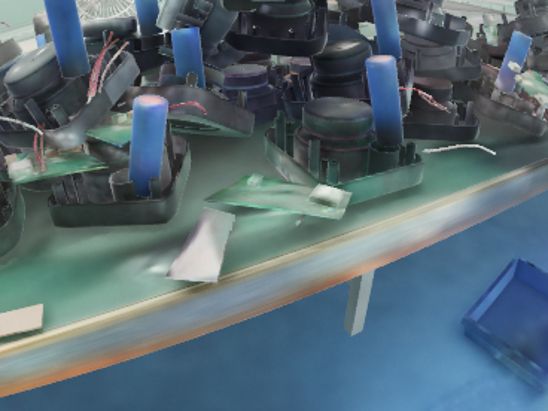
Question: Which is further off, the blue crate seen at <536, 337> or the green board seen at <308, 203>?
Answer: the blue crate

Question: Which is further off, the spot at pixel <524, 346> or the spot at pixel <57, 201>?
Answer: the spot at pixel <524, 346>

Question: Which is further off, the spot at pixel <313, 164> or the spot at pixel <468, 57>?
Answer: the spot at pixel <468, 57>

